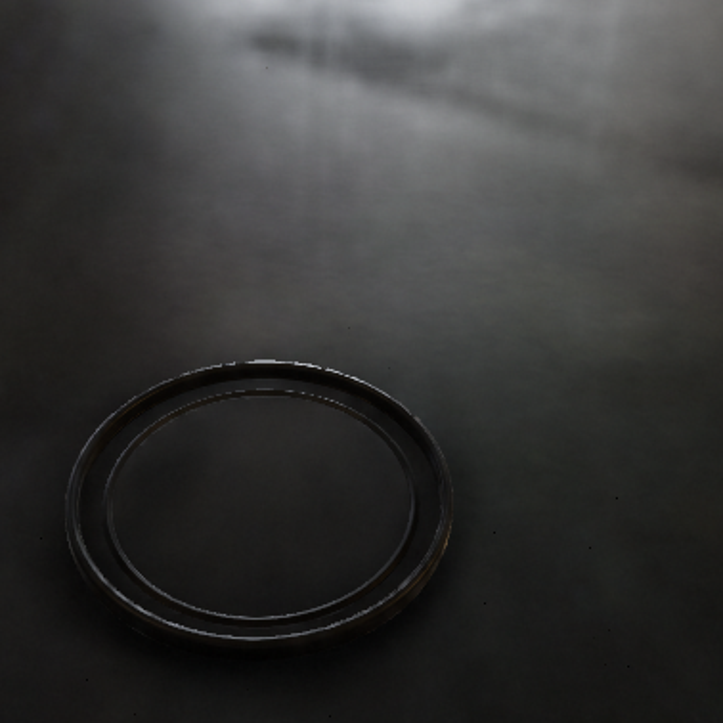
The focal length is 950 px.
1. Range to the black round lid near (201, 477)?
8.3 inches.
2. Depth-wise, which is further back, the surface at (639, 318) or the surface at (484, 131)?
The surface at (484, 131).
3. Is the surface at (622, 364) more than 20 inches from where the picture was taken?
No.
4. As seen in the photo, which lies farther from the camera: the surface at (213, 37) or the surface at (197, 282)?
The surface at (213, 37).
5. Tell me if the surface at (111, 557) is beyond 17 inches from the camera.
No.
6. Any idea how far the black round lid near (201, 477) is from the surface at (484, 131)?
8.2 inches.
